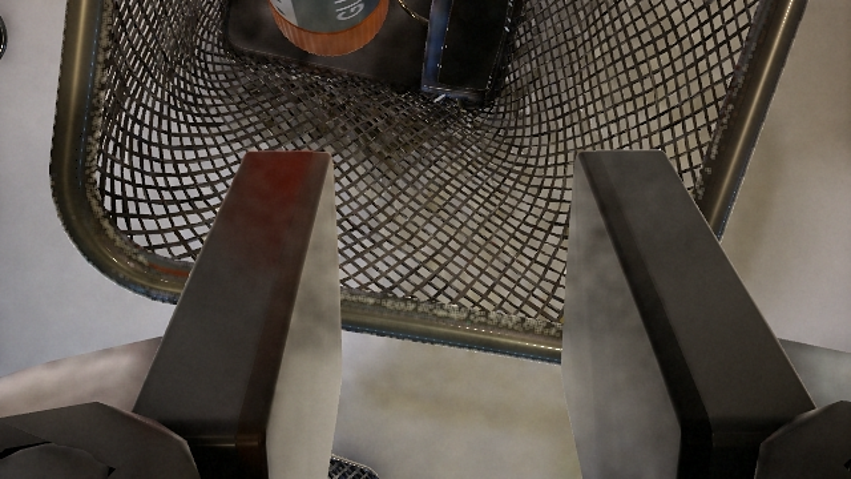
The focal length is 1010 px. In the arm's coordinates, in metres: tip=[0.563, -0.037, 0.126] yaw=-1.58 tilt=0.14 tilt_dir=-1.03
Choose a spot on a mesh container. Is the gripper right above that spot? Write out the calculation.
Mesh container: at (743, 109)
Where the gripper would land: (358, 11)
Error right in the image ≈ 0.052 m
Error up in the image ≈ -0.004 m
Image right, in the arm's axes = (cos(yaw), sin(yaw)) = (cos(-1.58), sin(-1.58)) = (-0.009, -1.000)
Image up, in the arm's axes = (-sin(yaw), cos(yaw)) = (1.000, -0.009)
Move = error right · image right + error up · image up = 0.052 · (-0.009, -1.000) + (-0.004) · (1.000, -0.009) = (-0.004, -0.052) m
Goal = tip + move = (0.563, -0.037) + (-0.004, -0.052) = (0.559, -0.089) m
Length of the move = √((-0.004)² + (-0.052)²) = 0.052 m
Lined up (within 0.02 m)? 0.052 ≥ 0.02, so no
